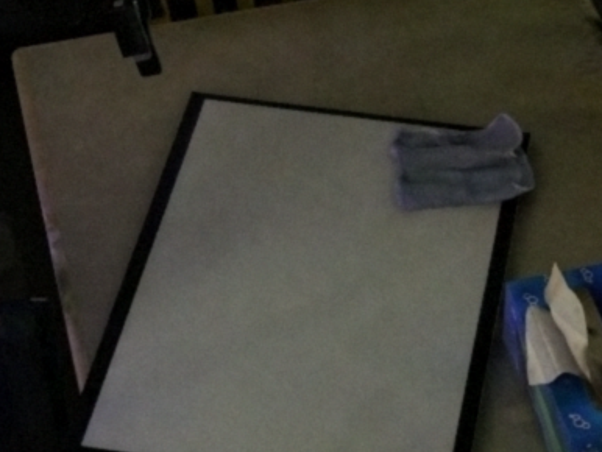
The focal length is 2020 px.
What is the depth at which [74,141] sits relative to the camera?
8.295ft

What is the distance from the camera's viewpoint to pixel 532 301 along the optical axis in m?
2.194

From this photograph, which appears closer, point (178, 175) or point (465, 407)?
point (465, 407)

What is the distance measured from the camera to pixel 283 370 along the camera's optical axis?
2239 mm

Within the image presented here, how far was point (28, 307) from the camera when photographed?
231.8cm

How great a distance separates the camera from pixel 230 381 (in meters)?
2.231

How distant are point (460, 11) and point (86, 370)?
2.494 ft

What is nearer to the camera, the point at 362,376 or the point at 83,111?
the point at 362,376

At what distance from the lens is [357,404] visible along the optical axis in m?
2.202

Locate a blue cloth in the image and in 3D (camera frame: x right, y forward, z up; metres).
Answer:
(474, 159), at (0.210, 2.443, 0.080)

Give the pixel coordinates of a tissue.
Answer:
(546,329)

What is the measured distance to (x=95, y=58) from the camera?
263.7cm

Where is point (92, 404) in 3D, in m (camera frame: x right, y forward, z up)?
(-0.228, 2.214, -0.195)

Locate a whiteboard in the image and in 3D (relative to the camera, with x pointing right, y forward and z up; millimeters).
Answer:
(362, 309), at (70, 2298, -95)

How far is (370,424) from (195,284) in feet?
0.945

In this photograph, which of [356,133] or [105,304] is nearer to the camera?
[105,304]

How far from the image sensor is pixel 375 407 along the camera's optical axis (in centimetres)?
219.8

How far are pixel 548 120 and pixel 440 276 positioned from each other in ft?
1.029

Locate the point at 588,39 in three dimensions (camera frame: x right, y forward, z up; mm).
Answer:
(376, 2636, 244)

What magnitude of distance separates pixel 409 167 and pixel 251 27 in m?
0.356
